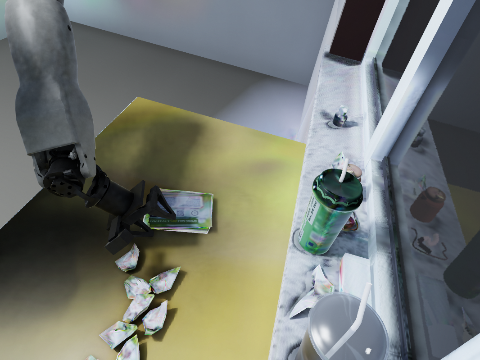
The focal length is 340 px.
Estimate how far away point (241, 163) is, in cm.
100.0
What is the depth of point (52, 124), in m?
0.566
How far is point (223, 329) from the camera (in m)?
0.640
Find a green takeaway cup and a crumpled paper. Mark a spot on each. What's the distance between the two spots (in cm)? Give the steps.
Green takeaway cup: at (313, 240), depth ≈ 56.4 cm
Crumpled paper: at (165, 278), depth ≈ 67.5 cm
Gap in the image plane ≈ 29.4 cm
Depth gap = 67.5 - 56.4 = 11.1 cm
Total distance = sqrt(gap in the image plane^2 + depth gap^2) = sqrt(29.4^2 + 11.1^2) = 31.4 cm
